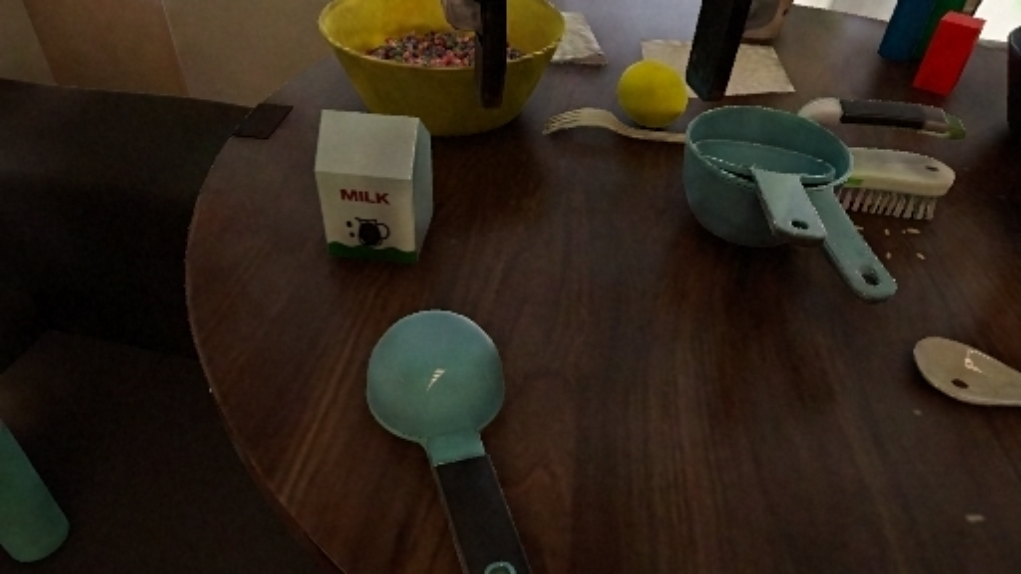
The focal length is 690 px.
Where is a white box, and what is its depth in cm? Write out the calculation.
Pixel: (395, 172)
Opposite edges: (367, 259), (379, 114)
Size in the image = √((379 - 367)² + (259 - 114)²) = 145 px
True size ≈ 7.9 cm
Distance = focal length × true size / size in the image = 690 × 7.9 / 145 = 37.6 cm
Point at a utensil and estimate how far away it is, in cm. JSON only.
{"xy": [595, 116], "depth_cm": 50.0}
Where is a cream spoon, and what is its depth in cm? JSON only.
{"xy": [956, 359], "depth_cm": 34.0}
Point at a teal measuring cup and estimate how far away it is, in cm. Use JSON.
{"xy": [710, 194], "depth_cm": 38.2}
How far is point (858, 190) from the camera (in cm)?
44.7
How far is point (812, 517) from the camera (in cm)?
27.4
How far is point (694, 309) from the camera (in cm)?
36.6
